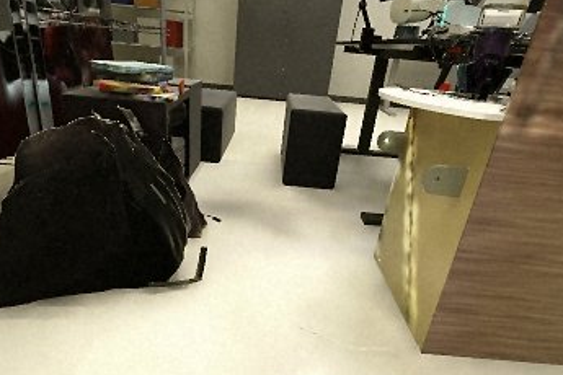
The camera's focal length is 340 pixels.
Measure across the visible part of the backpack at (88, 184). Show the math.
Real size ≈ 45.6 cm
Edge pixels: (80, 117), (102, 291)
Size in pixels = sqrt((102 - 80)^2 + (291 - 117)^2) = 175 px
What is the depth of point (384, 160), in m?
2.273
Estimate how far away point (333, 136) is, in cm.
158.4
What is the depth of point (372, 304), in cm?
94.7
